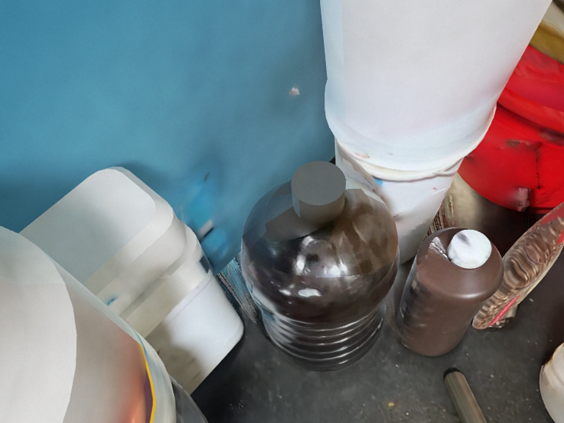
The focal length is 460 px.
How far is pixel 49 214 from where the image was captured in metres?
0.333

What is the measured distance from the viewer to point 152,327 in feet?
1.248

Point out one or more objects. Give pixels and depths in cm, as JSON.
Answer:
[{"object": "brown bottle", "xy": [437, 301], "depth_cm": 41.3}, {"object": "dark ribbed plastic bottle", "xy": [310, 292], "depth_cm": 36.6}]

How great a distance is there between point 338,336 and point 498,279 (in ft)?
0.512

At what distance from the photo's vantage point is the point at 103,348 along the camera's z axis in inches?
8.04

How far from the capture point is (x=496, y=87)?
0.334 m

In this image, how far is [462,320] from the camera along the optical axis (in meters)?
0.441

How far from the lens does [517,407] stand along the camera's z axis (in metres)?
0.512

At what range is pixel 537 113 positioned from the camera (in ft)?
1.412

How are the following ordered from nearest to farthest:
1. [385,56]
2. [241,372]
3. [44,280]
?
1. [44,280]
2. [385,56]
3. [241,372]

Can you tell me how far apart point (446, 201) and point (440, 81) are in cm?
37.8

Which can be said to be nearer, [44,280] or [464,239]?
[44,280]

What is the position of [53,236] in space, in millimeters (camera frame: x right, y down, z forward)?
(-160, 17, 323)

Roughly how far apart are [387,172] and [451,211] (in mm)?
270

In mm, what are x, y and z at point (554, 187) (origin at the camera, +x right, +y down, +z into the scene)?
(323, -28, 546)

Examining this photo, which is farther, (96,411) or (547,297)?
(547,297)

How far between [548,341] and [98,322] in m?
0.531

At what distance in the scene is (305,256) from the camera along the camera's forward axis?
0.353 meters
